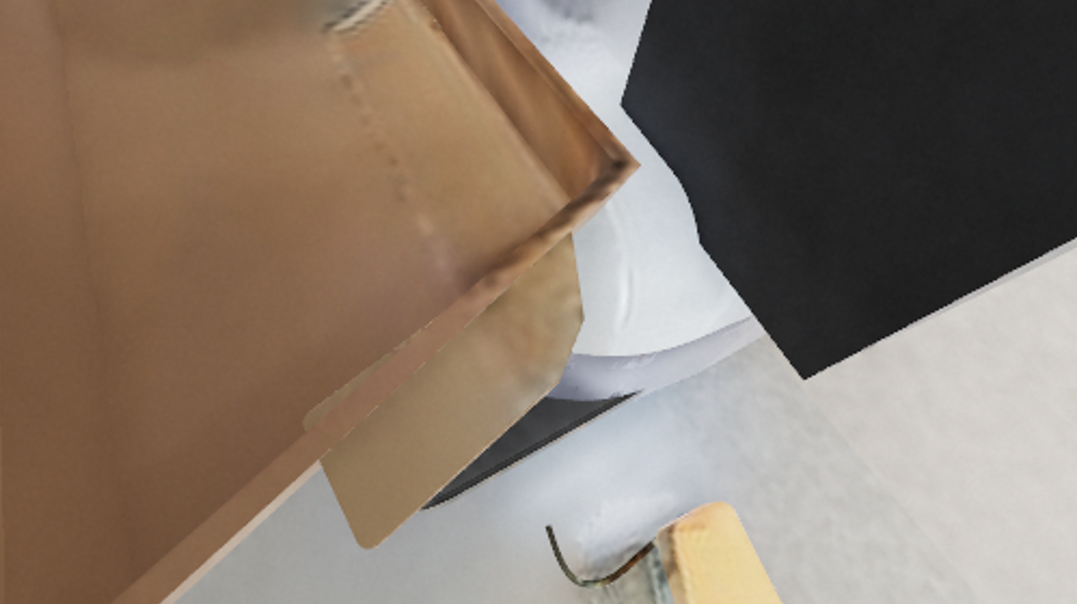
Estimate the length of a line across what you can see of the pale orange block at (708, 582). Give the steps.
Physical size ≈ 8.8 cm
Endpoints: (673, 601), (758, 558)
Size in pixels = √((758 − 673)² + (601 − 558)²) = 95 px
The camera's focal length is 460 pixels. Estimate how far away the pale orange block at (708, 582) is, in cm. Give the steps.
Depth = focal length × physical size ÷ size in pixels = 460 × 8.8 ÷ 95 = 42.6 cm
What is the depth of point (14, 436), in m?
0.11
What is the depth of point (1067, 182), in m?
0.09
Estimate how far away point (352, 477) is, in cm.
10.6
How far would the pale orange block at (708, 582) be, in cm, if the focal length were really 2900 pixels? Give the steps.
Depth = focal length × physical size ÷ size in pixels = 2900 × 8.8 ÷ 95 = 268.6 cm
